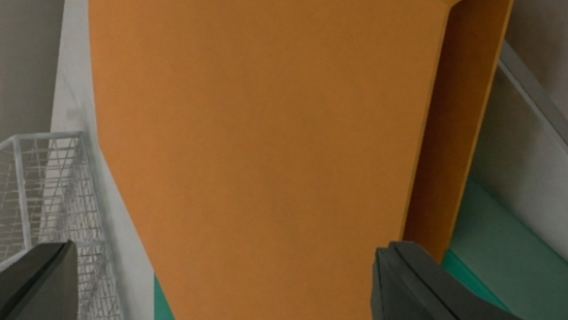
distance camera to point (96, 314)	65.1 centimetres
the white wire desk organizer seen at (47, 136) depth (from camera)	63.1 centimetres
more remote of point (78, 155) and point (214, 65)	point (78, 155)
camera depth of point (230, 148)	31.7 centimetres
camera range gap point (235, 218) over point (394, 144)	11.3 centimetres
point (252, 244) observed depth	31.1 centimetres
